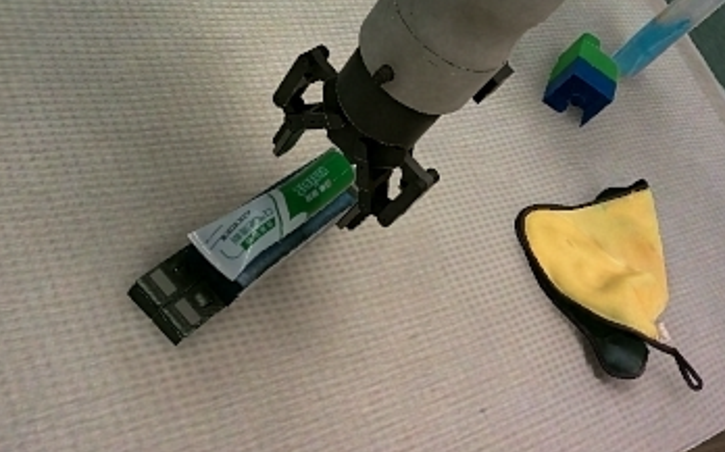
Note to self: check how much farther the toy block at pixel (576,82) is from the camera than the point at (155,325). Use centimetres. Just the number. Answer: 39.5
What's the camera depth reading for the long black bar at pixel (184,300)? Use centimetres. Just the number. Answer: 64.1
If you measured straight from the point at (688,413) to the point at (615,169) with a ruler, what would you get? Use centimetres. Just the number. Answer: 32.5
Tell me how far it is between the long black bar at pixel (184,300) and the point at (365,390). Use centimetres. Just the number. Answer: 18.7
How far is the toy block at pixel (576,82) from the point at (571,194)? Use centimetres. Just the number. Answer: 16.2
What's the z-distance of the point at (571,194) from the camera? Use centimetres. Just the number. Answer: 97.5
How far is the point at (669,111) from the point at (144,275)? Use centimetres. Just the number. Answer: 85.5
